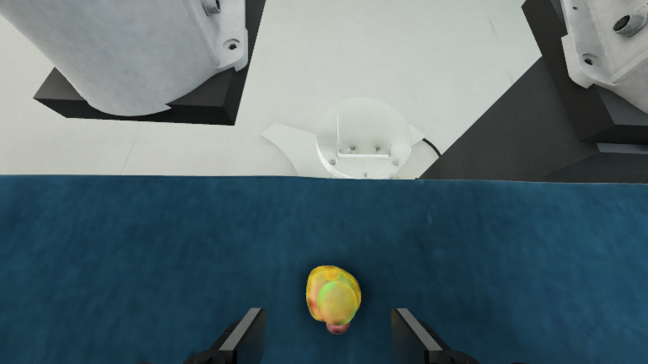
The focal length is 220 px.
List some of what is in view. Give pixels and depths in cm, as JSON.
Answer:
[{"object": "small yellow toy duck", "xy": [332, 303], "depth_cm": 12.2}]

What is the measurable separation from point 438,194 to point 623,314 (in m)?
0.143

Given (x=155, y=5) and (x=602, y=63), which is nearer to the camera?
(x=155, y=5)

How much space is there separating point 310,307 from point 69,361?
0.163m

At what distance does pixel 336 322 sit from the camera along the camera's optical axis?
0.122 m

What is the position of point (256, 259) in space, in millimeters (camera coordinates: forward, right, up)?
(168, -51, -59)

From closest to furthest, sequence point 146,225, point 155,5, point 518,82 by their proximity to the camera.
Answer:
1. point 155,5
2. point 146,225
3. point 518,82

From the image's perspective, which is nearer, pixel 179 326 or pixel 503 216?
pixel 179 326

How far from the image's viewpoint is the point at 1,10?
0.131 m

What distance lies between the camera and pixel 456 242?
0.173m

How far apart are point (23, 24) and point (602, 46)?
1.502 feet

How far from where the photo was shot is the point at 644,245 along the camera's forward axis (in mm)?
171

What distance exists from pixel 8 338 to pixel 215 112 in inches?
8.31

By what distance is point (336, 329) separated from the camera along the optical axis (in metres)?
0.127

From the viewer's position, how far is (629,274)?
164mm

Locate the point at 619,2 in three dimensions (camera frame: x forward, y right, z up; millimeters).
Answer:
(205, 274, 166)

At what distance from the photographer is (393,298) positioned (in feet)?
0.519

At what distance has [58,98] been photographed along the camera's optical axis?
0.195 metres
